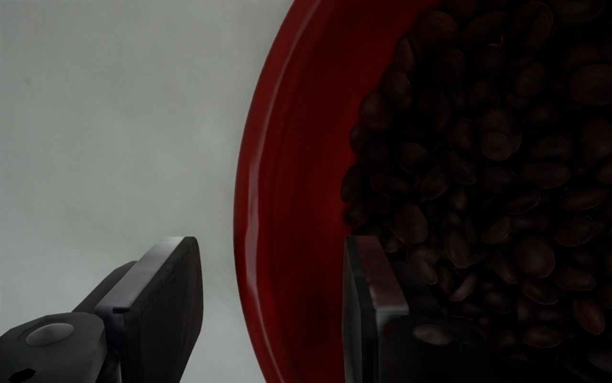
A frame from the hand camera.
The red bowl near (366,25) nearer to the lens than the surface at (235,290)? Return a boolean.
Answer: true
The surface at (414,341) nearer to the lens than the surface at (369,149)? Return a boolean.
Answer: true
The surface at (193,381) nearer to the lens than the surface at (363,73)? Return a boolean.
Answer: false
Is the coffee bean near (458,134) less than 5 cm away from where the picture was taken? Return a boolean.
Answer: false
